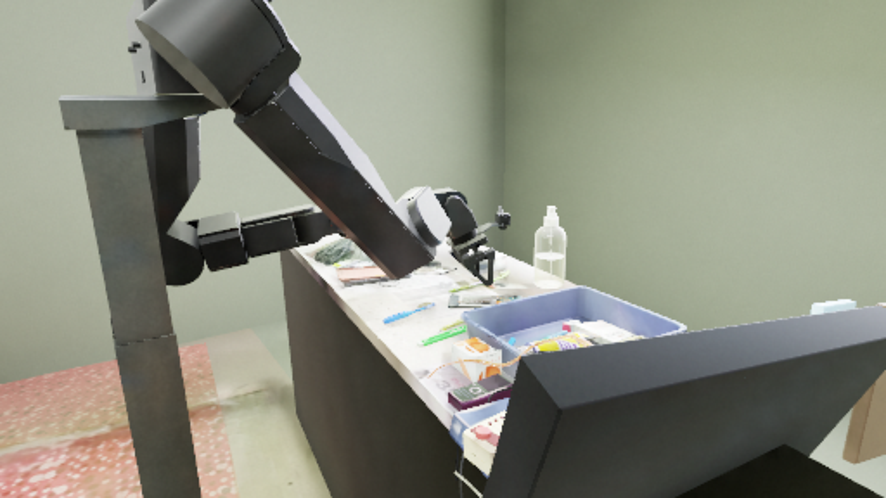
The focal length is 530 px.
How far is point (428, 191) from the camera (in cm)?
89.1
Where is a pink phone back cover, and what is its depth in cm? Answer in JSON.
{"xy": [365, 270], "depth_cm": 137.1}
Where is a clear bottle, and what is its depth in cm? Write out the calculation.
Pixel: (547, 267)
Opposite edges: (548, 288), (551, 226)
Apparent span = √((551 − 548)² + (288 − 226)²) = 62 px
True span ≈ 14.4 cm
Distance from the camera = focal length × true span / apparent span = 530 × 14.4 / 62 = 123.1 cm
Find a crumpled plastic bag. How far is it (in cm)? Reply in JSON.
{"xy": [341, 246], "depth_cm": 149.4}
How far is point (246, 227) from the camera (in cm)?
107.5
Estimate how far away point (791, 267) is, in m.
2.37
